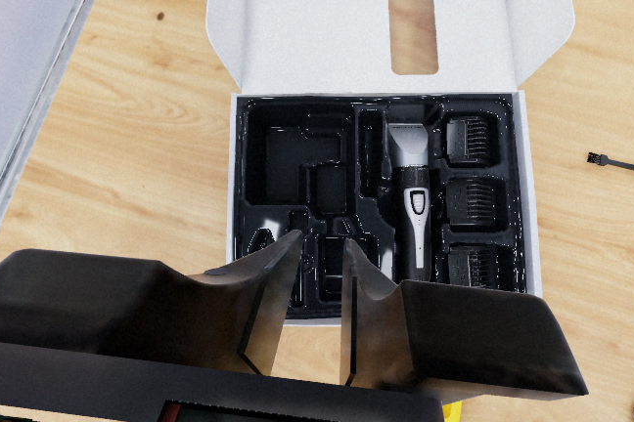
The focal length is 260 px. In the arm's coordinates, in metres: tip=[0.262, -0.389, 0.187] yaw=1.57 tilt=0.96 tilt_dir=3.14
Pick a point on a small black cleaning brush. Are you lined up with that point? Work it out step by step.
Small black cleaning brush: pixel (603, 160)
Where the gripper would land, going straight down: (328, 234)
Offset right in the picture ≈ 0.300 m
Offset up in the picture ≈ 0.116 m
Picture right, in the arm's axes = (cos(yaw), sin(yaw)) = (cos(1.57), sin(1.57)) = (0.001, 1.000)
Picture up, in the arm's axes = (-sin(yaw), cos(yaw)) = (-1.000, 0.001)
Move = offset right × picture right + offset up × picture up = 0.300 × (0.001, 1.000) + 0.116 × (-1.000, 0.001) = (-0.116, 0.300) m
Goal = tip + move = (0.262, -0.389) + (-0.116, 0.300) = (0.146, -0.089) m
Distance to move = √((-0.116)² + 0.300²) = 0.322 m
Lined up (within 0.02 m)? 0.322 ≥ 0.02, so no
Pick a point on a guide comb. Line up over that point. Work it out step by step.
Guide comb: pixel (476, 131)
Where the gripper would land, going straight down: (328, 234)
Offset right in the picture ≈ 0.134 m
Offset up in the picture ≈ 0.116 m
Picture right, in the arm's axes = (cos(yaw), sin(yaw)) = (cos(1.57), sin(1.57)) = (0.001, 1.000)
Picture up, in the arm's axes = (-sin(yaw), cos(yaw)) = (-1.000, 0.001)
Move = offset right × picture right + offset up × picture up = 0.134 × (0.001, 1.000) + 0.116 × (-1.000, 0.001) = (-0.116, 0.134) m
Goal = tip + move = (0.262, -0.389) + (-0.116, 0.134) = (0.146, -0.255) m
Distance to move = √((-0.116)² + 0.134²) = 0.177 m
Already lined up (within 0.02 m)? 0.177 ≥ 0.02, so no
